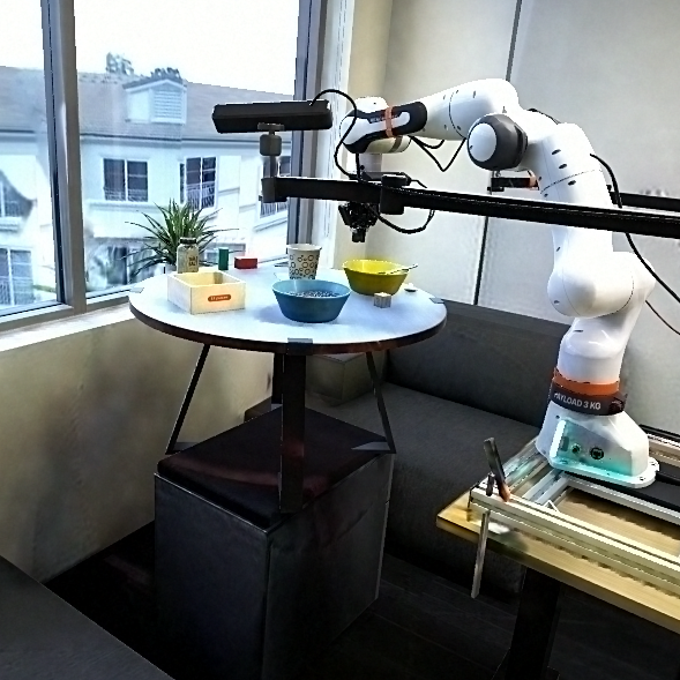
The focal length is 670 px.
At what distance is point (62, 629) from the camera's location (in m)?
1.415

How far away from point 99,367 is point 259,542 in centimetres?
85.0

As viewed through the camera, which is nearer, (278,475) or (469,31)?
(278,475)

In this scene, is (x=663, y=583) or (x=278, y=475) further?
(x=278, y=475)

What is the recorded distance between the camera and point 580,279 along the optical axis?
1.113 meters

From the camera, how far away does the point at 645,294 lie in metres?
1.214

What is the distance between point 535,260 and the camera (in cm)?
284.0

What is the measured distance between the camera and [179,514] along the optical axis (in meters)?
1.637

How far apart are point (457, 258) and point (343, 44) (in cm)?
103.0

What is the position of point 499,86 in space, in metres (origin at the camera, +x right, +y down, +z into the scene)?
(0.308, -0.492, 1.298)

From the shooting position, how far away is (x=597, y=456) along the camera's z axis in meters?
1.224

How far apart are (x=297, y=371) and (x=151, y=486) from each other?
3.655ft

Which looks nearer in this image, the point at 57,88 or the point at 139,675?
the point at 139,675

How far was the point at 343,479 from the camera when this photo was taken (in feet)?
5.619

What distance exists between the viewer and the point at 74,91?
1.879m

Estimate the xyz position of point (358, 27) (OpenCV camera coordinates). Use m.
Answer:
(0.076, -1.288, 2.760)

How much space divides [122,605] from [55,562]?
0.250 meters
